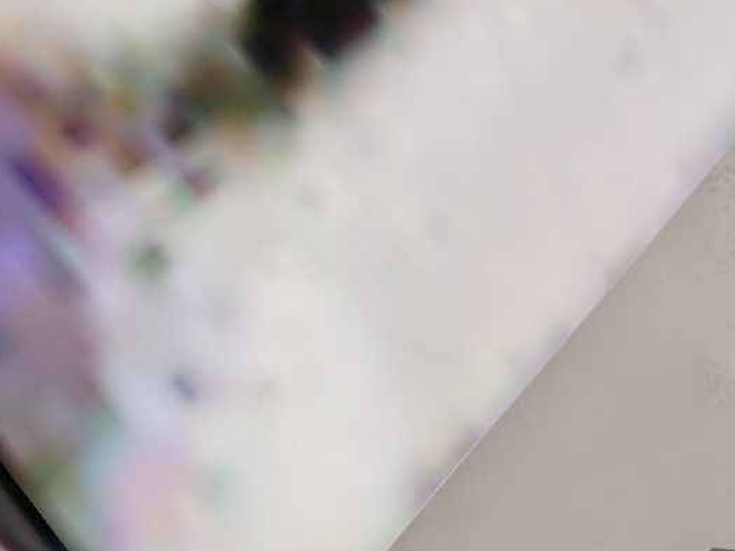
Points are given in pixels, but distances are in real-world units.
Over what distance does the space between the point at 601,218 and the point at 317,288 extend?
0.055 metres

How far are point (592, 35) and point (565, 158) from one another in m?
0.025

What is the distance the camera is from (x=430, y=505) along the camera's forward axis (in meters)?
0.228

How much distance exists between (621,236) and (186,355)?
0.265 feet

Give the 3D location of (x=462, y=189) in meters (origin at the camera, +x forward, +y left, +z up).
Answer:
(0.187, -0.015, 0.014)

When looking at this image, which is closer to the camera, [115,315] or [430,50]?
[115,315]

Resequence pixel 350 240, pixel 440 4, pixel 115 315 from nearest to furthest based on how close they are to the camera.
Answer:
pixel 115 315 < pixel 350 240 < pixel 440 4

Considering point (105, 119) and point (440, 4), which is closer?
point (105, 119)

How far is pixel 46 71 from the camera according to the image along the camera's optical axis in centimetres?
15.8

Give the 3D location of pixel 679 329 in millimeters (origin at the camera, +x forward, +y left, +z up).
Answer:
(270, -71, -12)

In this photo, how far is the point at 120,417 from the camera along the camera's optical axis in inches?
5.73

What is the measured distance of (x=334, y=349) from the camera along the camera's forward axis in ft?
0.550

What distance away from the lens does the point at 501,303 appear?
0.184 meters

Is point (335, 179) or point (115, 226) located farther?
point (335, 179)

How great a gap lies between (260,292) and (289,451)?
23 mm

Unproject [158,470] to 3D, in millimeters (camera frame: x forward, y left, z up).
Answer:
(146, 26, -25)

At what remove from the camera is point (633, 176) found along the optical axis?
20.2cm

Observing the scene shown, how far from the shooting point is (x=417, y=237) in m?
0.181

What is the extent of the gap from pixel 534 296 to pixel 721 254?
0.367ft

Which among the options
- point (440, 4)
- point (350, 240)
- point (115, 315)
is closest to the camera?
point (115, 315)

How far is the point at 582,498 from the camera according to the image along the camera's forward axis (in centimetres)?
24.4

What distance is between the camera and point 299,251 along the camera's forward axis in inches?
6.72
